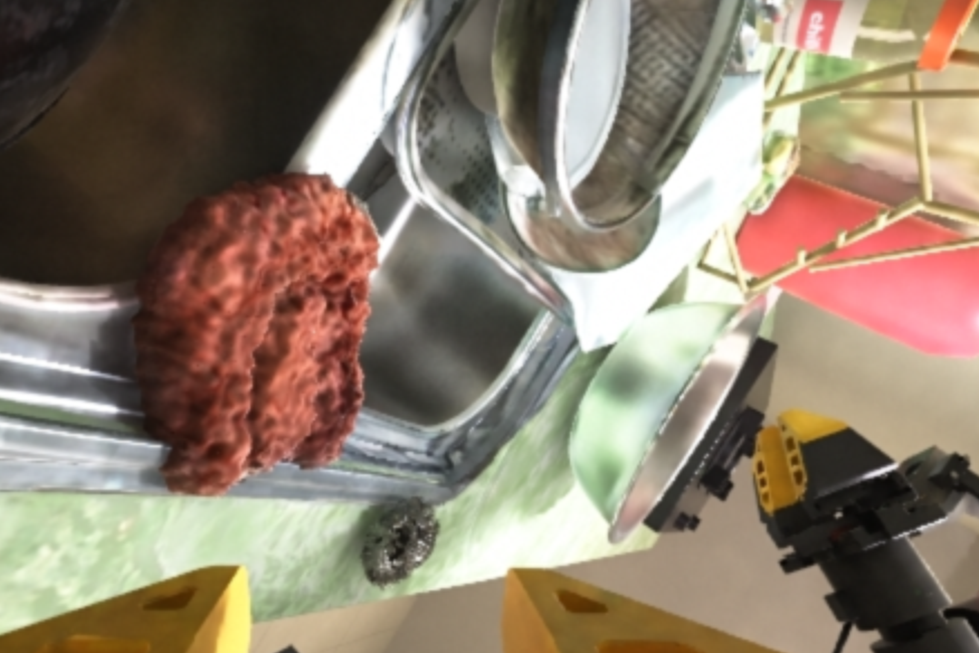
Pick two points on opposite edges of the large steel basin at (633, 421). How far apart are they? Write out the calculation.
Actual size ≈ 20.6 cm
Edges: (590, 502), (711, 302)
Apparent size = √((711 − 590)² + (502 − 302)²) = 234 px
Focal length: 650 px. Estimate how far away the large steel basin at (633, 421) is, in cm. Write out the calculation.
Depth = focal length × actual size ÷ apparent size = 650 × 20.6 ÷ 234 = 57.2 cm
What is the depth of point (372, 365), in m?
0.494
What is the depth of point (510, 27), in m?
0.276
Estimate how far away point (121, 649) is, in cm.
6.9
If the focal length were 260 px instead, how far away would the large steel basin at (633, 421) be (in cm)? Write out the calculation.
Depth = focal length × actual size ÷ apparent size = 260 × 20.6 ÷ 234 = 22.9 cm
